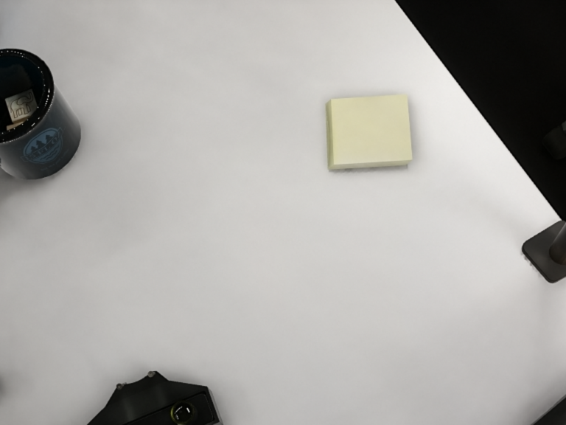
**Figure out the depth difference between the chair at <553, 142> and the closer pixel <282, 193>
Use cm. Digits only.**
78

**How far is the chair at <553, 142> located from pixel <6, 178> (cm)? Digits only.**
112

**camera to pixel <505, 155> distance pls
Use cm. Digits only.**
77

**What is the depth value of pixel <361, 189> (cm)? Digits only.**
77

**In three-dimensional space, how far apart are pixel <340, 291> and pixel <556, 192> (cm)? Digits only.**
98

**How far is pixel <6, 178> from me, looking through this camera (cm)? Digits only.**
81

**How far from the camera would you say pixel <556, 192> is (cm)? Digits only.**
158

**Distance, pixel <505, 155> to pixel <361, 189> (cm)? Digits only.**
15

